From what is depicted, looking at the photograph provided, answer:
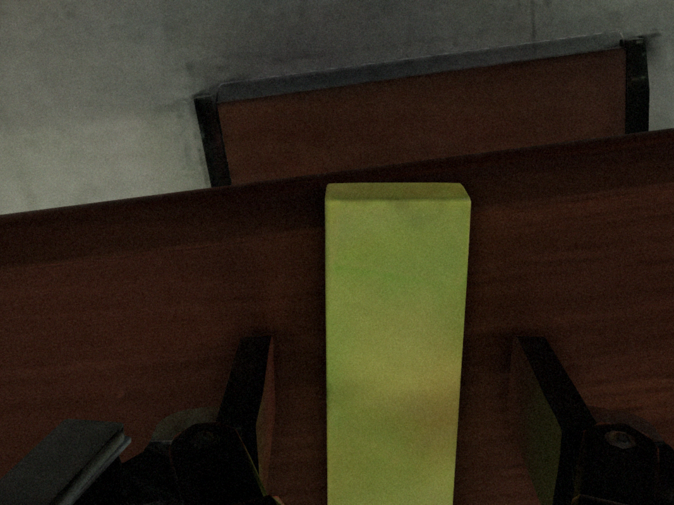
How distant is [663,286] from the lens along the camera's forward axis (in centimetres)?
16.2

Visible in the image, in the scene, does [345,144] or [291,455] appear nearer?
[291,455]

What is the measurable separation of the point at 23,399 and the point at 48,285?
3.2 centimetres

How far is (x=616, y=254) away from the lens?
0.159m

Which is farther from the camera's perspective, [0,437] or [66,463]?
[0,437]

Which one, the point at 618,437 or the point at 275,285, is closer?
the point at 618,437

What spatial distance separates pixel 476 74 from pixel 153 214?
2.365 ft

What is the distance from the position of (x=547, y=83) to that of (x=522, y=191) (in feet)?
2.386

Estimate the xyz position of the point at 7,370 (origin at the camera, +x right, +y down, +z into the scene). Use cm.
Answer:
(-7.8, 2.8, 17.0)

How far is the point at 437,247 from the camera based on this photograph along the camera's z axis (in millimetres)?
143

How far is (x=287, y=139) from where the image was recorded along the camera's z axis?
0.849m

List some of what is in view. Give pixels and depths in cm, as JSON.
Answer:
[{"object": "yellow block", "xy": [386, 413], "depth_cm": 15.6}]

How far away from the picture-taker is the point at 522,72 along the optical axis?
2.705 feet

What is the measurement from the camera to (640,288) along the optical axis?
16.2cm

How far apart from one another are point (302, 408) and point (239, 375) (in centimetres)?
3.5

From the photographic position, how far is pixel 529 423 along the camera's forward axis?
144mm

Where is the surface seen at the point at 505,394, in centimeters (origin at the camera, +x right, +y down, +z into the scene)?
(4.1, 3.4, 17.1)

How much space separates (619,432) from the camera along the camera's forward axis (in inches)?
4.59
